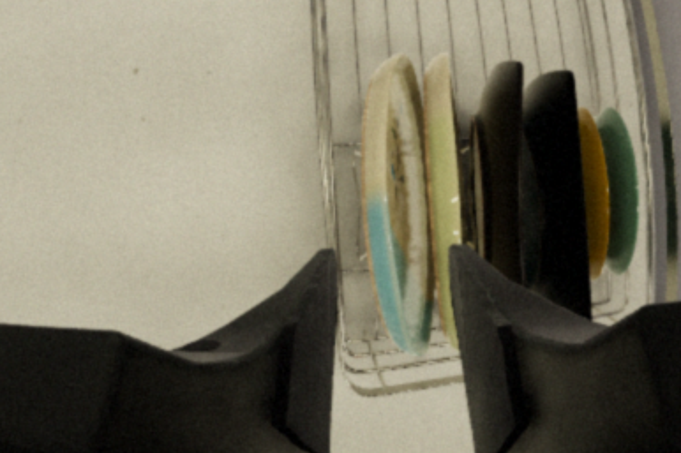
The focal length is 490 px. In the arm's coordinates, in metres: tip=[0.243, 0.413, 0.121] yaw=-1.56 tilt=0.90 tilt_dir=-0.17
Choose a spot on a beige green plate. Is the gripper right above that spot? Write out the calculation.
Beige green plate: pixel (434, 103)
Going straight down, the gripper lands at: (327, 221)
Gap right in the image ≈ 0.052 m
Gap up in the image ≈ 0.065 m
Image right, in the arm's axes = (cos(yaw), sin(yaw)) = (cos(-1.56), sin(-1.56)) = (0.011, -1.000)
Image up, in the arm's axes = (-sin(yaw), cos(yaw)) = (1.000, 0.011)
Move = gap right × image right + gap up × image up = 0.052 × (0.011, -1.000) + 0.065 × (1.000, 0.011) = (0.066, -0.051) m
Target = tip + move = (0.243, 0.413) + (0.066, -0.051) = (0.309, 0.362) m
Length of the move = √(0.066² + (-0.051)²) = 0.083 m
Lined up (within 0.02 m)? 0.083 ≥ 0.02, so no
